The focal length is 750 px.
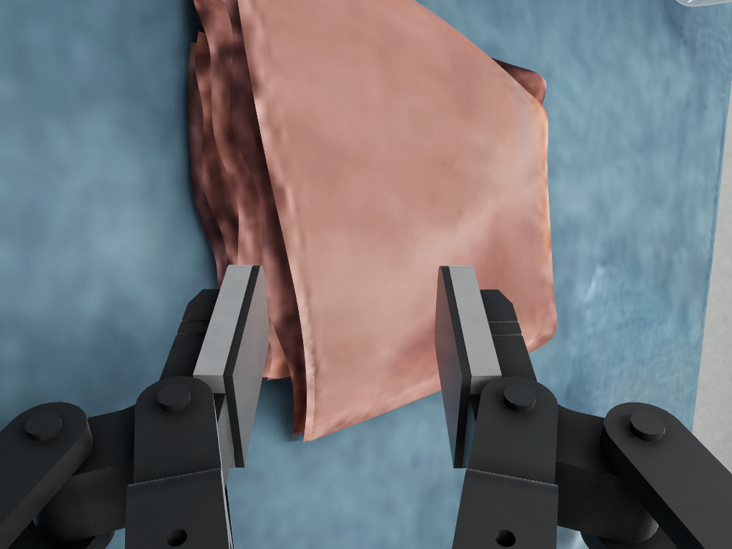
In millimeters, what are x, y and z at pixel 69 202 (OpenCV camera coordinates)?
(-68, -17, 171)

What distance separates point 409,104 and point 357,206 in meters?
0.034

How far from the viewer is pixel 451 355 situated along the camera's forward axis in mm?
136

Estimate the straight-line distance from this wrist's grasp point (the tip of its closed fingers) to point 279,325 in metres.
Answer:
0.045

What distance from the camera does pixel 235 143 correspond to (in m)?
0.184

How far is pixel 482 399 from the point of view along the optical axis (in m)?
0.117

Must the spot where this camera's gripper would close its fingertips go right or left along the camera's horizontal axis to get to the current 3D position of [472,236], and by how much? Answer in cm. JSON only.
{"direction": "right", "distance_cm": 3.5}

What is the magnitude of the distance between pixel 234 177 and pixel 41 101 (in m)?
0.046

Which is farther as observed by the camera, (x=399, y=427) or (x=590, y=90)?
(x=590, y=90)

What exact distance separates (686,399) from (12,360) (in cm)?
37.9

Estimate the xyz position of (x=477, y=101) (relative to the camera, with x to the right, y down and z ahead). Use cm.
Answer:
(3.4, -5.2, 22.5)

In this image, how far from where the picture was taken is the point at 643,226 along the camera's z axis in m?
0.370

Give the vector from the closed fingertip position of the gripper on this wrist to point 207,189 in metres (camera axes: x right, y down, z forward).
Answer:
(-0.037, -0.030, 0.033)

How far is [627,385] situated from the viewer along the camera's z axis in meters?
0.378

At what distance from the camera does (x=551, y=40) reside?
0.297 m

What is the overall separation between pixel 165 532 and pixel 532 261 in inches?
7.49

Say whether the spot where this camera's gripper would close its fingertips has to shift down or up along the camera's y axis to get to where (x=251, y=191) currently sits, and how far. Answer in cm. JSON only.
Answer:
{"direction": "up", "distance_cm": 3.0}

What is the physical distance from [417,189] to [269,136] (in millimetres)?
50

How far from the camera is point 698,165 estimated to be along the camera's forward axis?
406mm

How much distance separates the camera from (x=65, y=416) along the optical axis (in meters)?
0.114

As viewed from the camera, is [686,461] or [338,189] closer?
[686,461]

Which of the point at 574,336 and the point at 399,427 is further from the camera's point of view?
the point at 574,336

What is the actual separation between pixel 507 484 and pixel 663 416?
3.3cm

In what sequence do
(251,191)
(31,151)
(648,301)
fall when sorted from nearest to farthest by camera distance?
1. (31,151)
2. (251,191)
3. (648,301)

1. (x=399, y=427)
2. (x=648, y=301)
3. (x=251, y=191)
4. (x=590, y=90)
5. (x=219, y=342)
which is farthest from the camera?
(x=648, y=301)

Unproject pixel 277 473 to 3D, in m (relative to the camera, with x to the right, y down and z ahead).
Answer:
(-0.027, 0.060, 0.224)

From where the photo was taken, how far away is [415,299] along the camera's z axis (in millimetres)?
212
